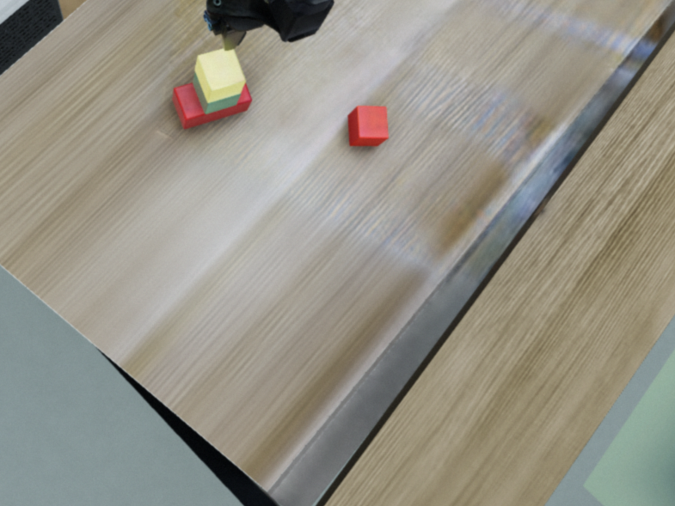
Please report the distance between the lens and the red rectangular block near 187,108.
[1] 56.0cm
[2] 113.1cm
1
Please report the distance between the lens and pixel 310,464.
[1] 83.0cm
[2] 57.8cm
2
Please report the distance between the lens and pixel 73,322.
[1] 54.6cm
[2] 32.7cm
1
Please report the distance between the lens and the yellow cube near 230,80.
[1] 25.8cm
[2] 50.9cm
2
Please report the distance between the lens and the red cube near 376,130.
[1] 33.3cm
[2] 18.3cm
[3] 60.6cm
3
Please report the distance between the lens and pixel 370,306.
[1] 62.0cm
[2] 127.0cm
1
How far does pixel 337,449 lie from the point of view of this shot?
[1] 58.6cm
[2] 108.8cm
1
